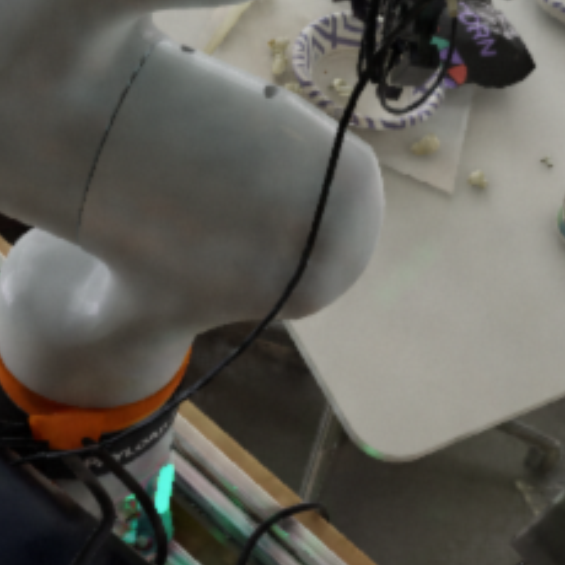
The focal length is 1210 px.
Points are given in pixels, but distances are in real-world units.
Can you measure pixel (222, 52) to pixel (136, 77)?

654 millimetres

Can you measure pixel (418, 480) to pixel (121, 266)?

1311 millimetres

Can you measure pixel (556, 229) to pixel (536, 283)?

73 millimetres

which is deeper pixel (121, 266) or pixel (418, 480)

Pixel (418, 480), by depth.

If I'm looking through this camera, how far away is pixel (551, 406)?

That's 1959 millimetres.

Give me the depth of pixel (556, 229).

I'd estimate 1164 millimetres.

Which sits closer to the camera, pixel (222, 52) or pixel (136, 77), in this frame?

Pixel (136, 77) is nearer.

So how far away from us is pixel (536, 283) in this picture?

Roughly 1122 millimetres.

